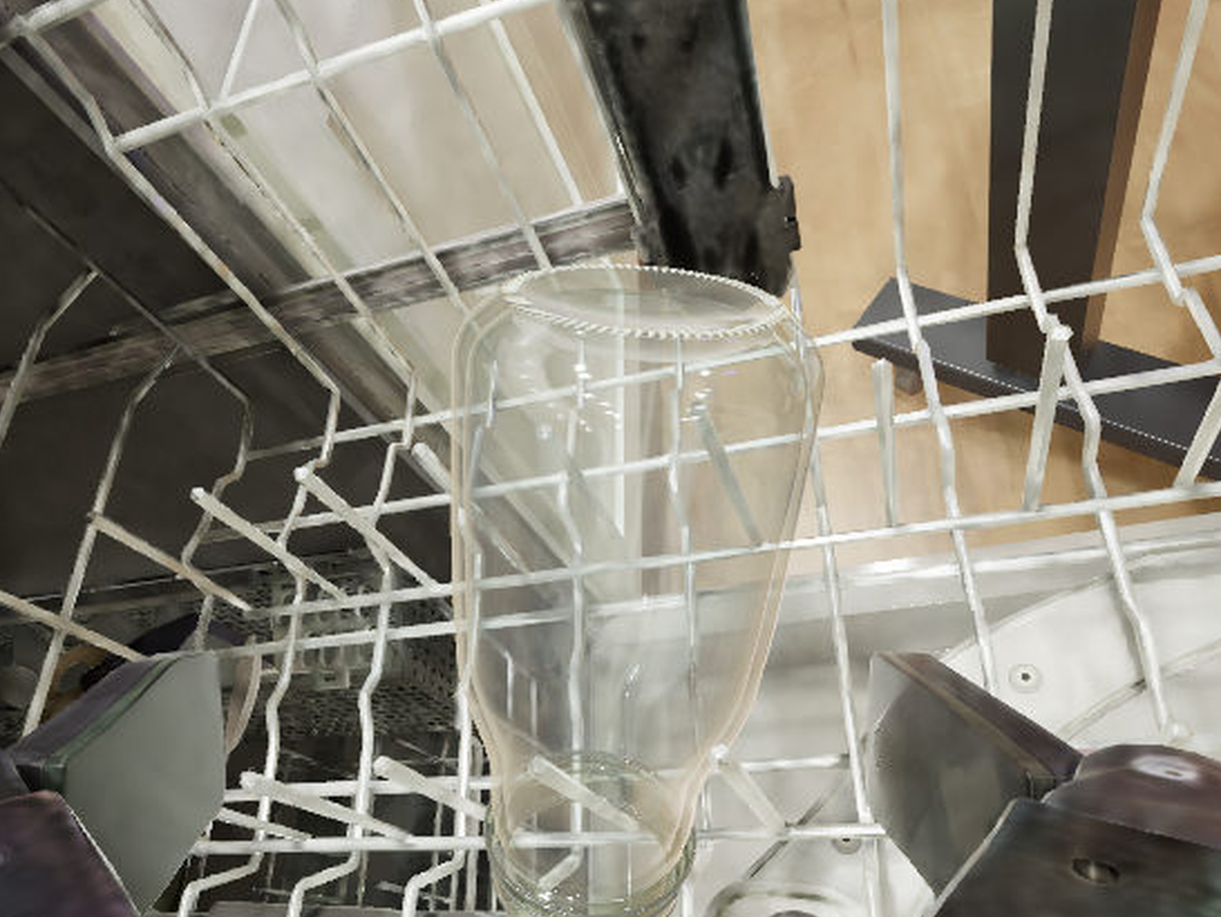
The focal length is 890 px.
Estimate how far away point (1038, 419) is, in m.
0.235
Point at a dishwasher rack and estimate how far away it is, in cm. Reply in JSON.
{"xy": [698, 70], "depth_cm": 27.1}
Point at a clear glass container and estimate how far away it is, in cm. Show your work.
Location: (584, 687)
Edge pixels: (454, 594), (782, 594)
Size in pixels = 782 - 454 = 328 px
True size ≈ 7.0 cm
Distance from the camera = focal length · true size / size in pixels = 890 · 7.0 / 328 = 19.0 cm
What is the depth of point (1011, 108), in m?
0.591
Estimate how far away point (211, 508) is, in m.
0.293
